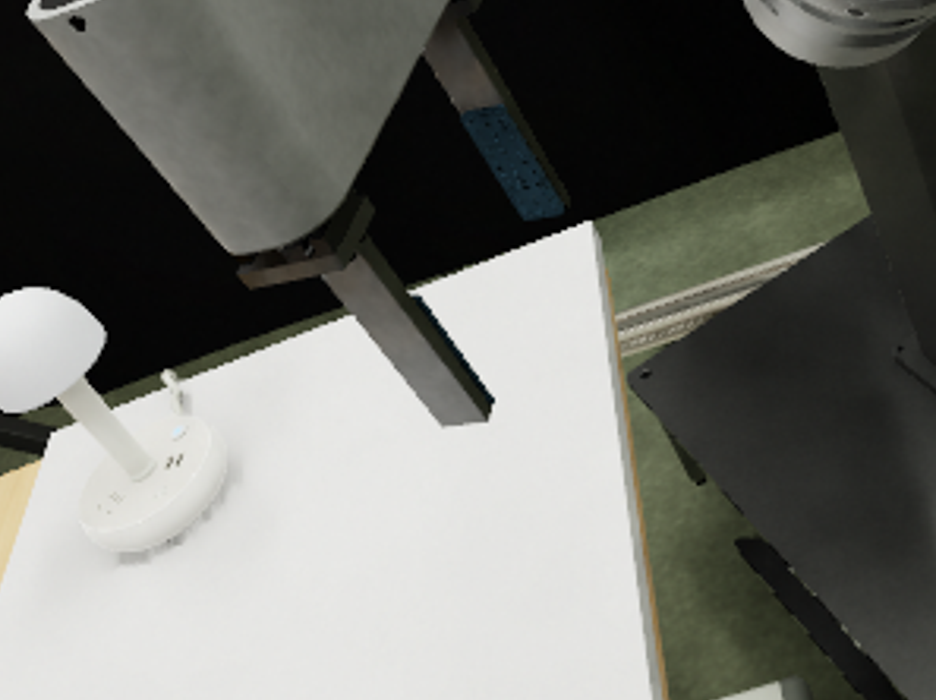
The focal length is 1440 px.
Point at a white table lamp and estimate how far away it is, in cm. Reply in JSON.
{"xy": [26, 345], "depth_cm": 95.2}
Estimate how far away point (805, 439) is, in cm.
128.3
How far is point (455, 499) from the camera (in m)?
0.94
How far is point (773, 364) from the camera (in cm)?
137.6
